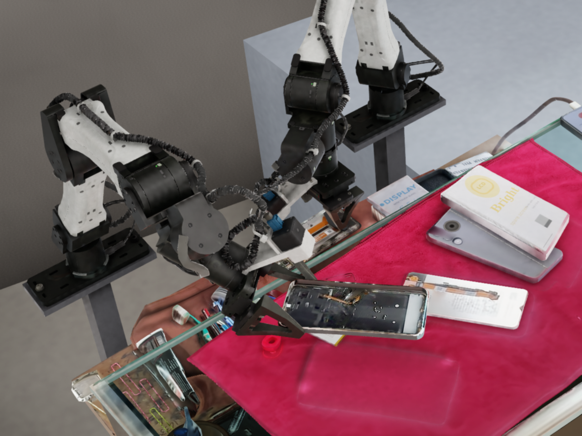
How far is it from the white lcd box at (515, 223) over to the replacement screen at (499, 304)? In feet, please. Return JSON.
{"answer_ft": 0.4}
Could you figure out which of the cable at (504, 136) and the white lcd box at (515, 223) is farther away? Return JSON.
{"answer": "cable"}
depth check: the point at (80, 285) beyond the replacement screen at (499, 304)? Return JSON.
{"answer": true}
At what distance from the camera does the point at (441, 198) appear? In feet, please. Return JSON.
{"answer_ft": 5.9}
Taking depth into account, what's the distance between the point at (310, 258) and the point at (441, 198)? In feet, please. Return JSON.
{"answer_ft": 1.1}
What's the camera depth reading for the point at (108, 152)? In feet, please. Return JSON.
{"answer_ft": 5.2}
